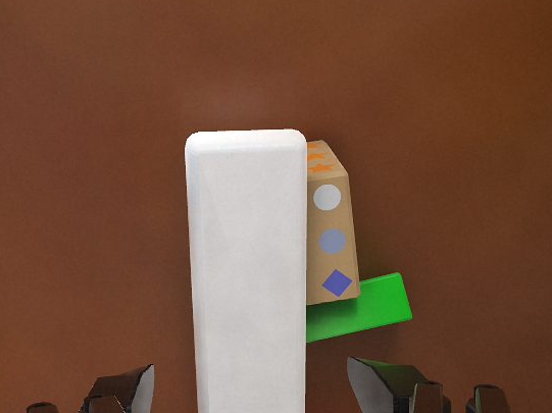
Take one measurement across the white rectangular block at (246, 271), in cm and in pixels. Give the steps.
Real span ≈ 4.2 cm
Opposite edges: (190, 271), (306, 271)
Span in the image = 306 - 190 = 116 px
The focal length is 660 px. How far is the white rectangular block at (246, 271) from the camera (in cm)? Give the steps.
Depth = focal length · real span / span in the image = 660 · 4.2 / 116 = 23.9 cm
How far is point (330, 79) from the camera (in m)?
0.282
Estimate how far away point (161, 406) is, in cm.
32.9
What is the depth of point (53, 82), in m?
0.279
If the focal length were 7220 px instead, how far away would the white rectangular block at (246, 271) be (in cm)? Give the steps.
Depth = focal length · real span / span in the image = 7220 · 4.2 / 116 = 261.4 cm
